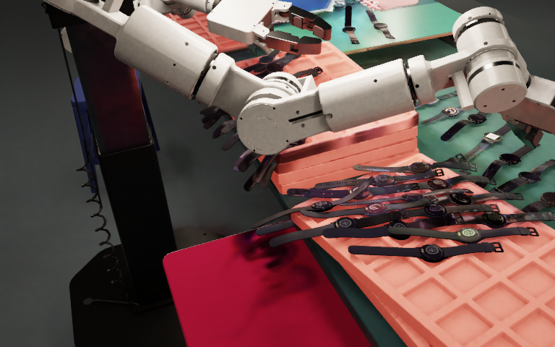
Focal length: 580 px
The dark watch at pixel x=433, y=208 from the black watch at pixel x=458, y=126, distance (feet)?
Roughly 1.4 feet.
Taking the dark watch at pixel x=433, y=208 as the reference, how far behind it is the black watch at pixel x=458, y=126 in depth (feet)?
Roughly 1.2 feet.
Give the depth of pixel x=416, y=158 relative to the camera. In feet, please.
Roughly 4.0 feet.
